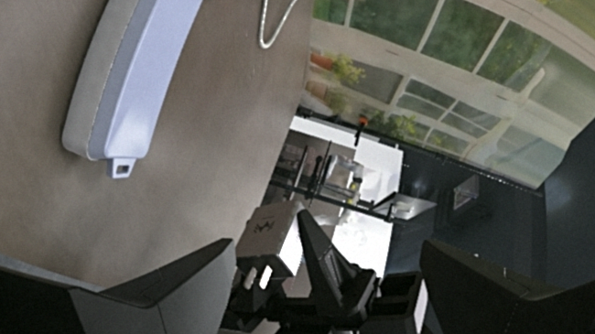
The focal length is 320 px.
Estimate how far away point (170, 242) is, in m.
0.331
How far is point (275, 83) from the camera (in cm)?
61.3
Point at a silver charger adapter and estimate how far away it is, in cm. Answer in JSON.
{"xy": [262, 249], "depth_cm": 20.5}
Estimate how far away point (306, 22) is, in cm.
70.9
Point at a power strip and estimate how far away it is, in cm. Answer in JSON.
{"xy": [147, 59], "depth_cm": 13.8}
